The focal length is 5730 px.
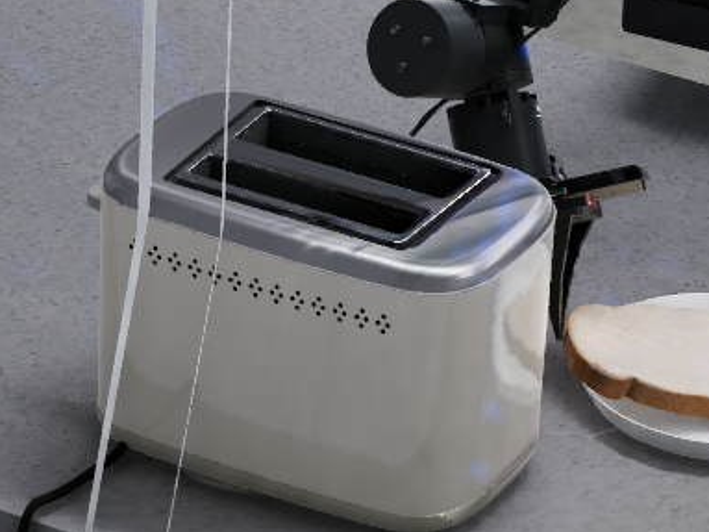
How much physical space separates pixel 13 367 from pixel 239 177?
228 mm

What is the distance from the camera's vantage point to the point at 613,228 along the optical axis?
3726 mm

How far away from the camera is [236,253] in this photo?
10.937 ft

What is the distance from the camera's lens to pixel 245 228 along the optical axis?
3329 millimetres

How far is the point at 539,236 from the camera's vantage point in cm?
335.3

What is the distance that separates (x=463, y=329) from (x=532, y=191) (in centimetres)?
11.2

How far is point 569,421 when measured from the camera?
3.506 metres

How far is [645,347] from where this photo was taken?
3.528 m

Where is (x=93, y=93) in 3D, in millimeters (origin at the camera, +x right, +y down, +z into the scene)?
(-176, -116, 3862)

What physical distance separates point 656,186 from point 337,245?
0.517 metres

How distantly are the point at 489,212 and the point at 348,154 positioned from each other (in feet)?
0.413

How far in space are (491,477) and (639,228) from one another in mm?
384

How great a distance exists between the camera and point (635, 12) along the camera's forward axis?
3.837 meters

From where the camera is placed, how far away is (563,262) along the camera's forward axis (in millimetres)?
3517

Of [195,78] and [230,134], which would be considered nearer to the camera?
[230,134]

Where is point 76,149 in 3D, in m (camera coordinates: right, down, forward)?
(-0.184, -0.077, 3.791)

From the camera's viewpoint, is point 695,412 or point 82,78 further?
point 82,78

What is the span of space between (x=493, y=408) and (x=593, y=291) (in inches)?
12.00

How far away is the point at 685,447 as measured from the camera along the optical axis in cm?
346.0

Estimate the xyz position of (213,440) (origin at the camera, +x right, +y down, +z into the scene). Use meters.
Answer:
(-0.083, 0.103, 3.400)
